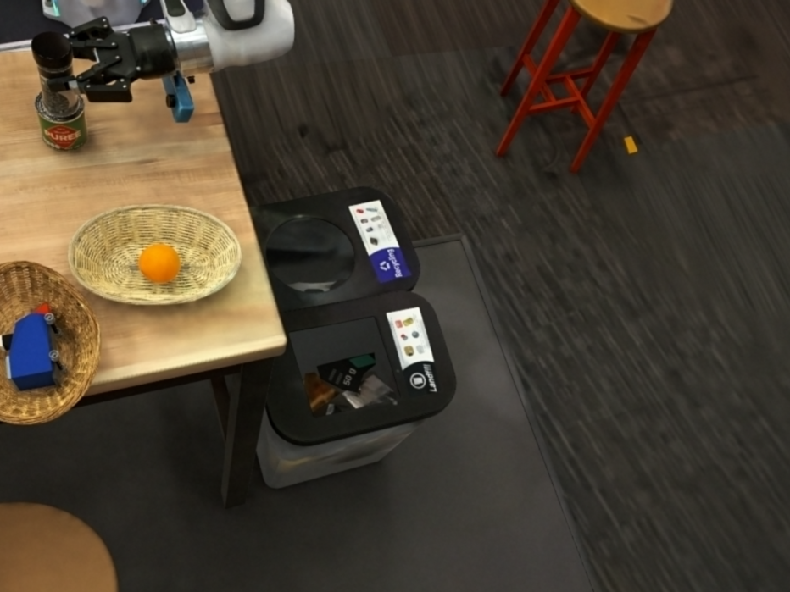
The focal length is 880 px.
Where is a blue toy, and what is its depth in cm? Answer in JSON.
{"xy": [39, 331], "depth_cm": 117.2}
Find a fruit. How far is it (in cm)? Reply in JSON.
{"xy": [159, 266], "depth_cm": 126.3}
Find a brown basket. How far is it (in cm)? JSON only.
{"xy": [88, 369], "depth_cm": 116.2}
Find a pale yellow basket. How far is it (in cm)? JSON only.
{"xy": [96, 269], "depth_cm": 127.3}
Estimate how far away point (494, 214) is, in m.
2.78
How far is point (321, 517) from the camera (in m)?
2.21
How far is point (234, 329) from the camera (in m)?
1.31
